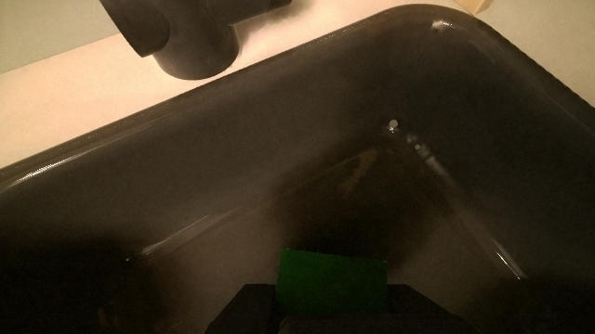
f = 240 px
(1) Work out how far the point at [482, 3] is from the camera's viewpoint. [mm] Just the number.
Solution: 113
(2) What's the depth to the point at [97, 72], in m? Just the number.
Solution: 0.103
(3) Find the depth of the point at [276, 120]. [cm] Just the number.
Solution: 11.6
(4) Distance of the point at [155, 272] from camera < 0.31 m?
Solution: Yes
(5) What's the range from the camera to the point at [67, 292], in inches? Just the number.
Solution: 4.1
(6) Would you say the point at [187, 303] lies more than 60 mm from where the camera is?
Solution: Yes
